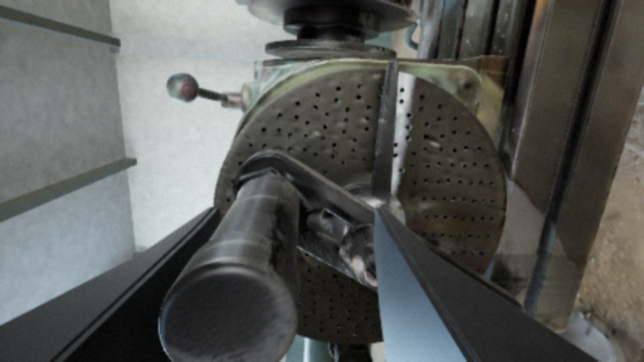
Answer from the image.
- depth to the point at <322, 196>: 127 mm
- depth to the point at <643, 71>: 204 mm
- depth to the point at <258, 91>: 286 mm
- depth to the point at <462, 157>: 155 mm
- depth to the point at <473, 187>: 160 mm
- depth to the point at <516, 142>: 217 mm
